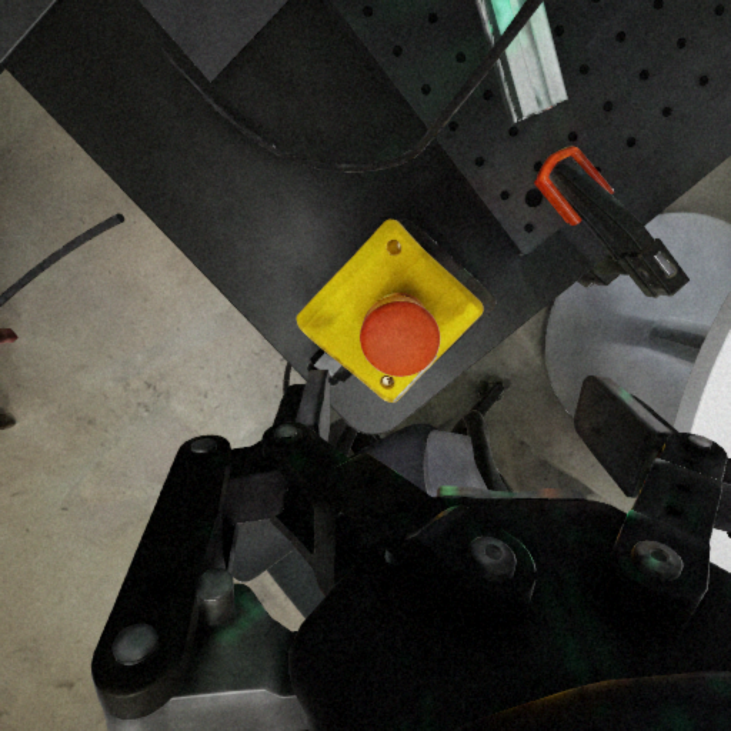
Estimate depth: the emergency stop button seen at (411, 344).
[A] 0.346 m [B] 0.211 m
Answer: B
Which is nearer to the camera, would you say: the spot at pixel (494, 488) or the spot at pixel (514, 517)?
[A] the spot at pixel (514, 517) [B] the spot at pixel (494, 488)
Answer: A
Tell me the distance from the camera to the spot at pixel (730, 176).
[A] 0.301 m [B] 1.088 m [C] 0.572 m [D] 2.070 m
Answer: B
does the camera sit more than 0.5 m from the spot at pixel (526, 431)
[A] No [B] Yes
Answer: B
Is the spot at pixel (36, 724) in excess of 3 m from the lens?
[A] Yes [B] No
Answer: B
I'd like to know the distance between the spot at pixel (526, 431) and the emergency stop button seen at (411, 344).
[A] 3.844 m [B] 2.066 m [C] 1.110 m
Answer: C
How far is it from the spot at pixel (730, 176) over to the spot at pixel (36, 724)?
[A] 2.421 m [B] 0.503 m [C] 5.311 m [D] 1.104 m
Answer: A
